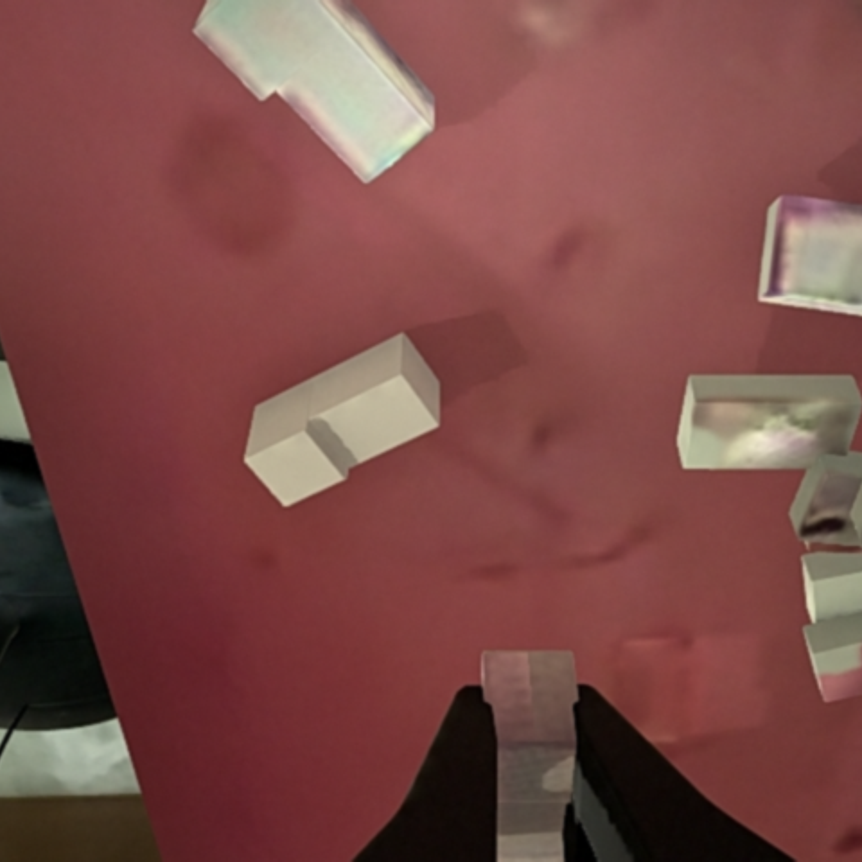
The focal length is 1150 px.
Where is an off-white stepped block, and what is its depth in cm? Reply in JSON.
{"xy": [263, 35], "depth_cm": 11.7}
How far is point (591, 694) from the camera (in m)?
0.119
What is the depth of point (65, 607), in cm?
111.2
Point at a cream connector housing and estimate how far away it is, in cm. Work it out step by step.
Pixel: (333, 421)
Edge pixels: (249, 467), (434, 375)
Size in pixels = √((434 - 249)² + (467 - 375)²) = 207 px
True size ≈ 2.7 cm
Distance = focal length · true size / size in pixels = 1150 · 2.7 / 207 = 15.0 cm
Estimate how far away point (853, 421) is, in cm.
14.1
